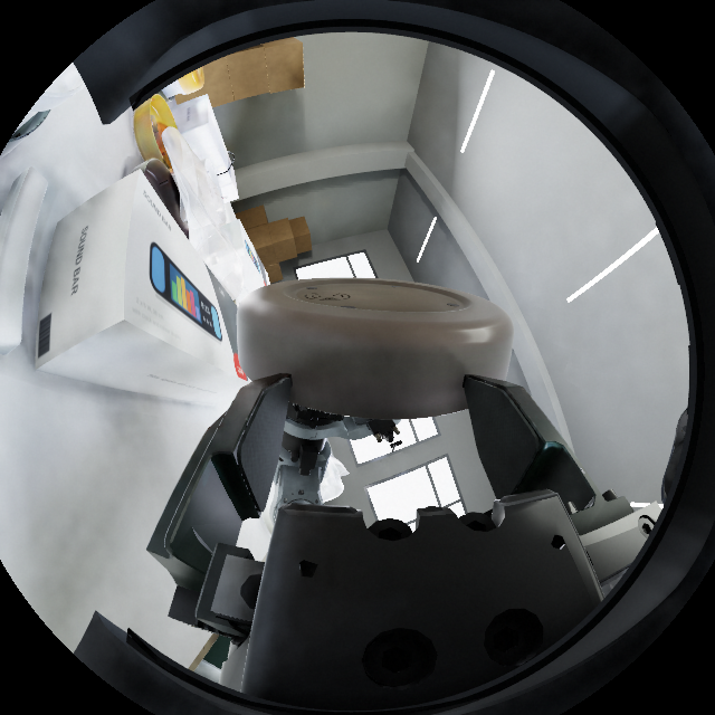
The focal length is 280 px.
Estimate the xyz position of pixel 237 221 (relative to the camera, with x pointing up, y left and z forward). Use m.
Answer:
(0.372, 0.329, 0.666)

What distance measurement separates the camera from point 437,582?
0.063 ft

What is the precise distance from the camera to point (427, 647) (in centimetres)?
1.5

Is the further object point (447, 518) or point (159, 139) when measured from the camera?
point (159, 139)

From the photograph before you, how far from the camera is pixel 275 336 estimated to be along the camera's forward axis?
10.9 cm

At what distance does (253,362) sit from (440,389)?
0.083 m

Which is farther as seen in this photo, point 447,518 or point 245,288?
point 245,288

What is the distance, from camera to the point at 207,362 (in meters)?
0.232

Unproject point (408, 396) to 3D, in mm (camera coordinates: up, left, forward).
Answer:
(-14, -19, 104)

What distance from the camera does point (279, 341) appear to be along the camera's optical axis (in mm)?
108

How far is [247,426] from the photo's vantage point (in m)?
0.064

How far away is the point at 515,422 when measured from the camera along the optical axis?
0.220ft

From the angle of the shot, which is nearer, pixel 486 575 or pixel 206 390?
pixel 486 575

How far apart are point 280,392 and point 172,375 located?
20.2 cm

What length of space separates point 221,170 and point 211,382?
63.3cm

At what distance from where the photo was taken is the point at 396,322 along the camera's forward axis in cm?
10.3

